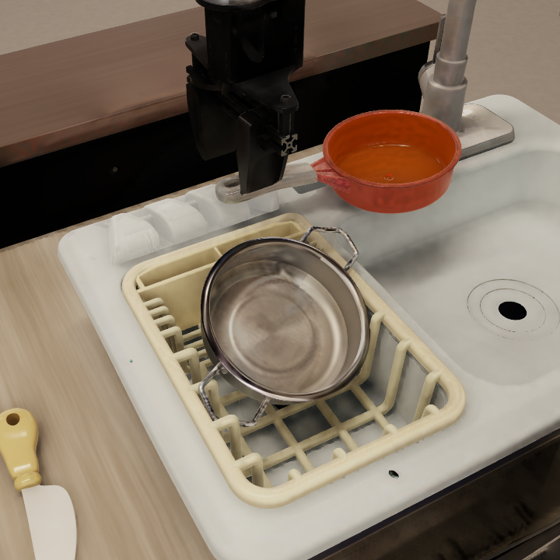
Which is farther away in this picture, the orange kitchen utensil located at column 393, row 157 or the knife located at column 19, row 460? Answer in a sentence. -> The orange kitchen utensil is further away.
In this photo, does the silver metal pot located at column 302, row 332 lie less than 22 cm from the point the shot was taken from? Answer yes or no. -> No.
what's the gap in depth from the surface at column 222, row 551 to the yellow dish rack located at column 177, row 295
Measure in centimetres. Tell me briefly. -> 12.7 cm, approximately.
How far back from the lens is the surface at column 204, row 460? Measure in centimetres. Answer in a sentence. -> I'd say 36.6 cm.
What distance is the surface at column 392, row 390 from the camera at? Measure in centimetres. Answer in a sentence. -> The depth is 43.7 cm.
In this picture, how far from the camera is the surface at column 259, row 519? Measure in centimetres. Tell me briefly. -> Roughly 34.3 cm from the viewpoint.
Which is nearest the camera out of the surface at column 342, row 341 and the surface at column 239, row 29? Answer in a sentence. -> It's the surface at column 239, row 29.
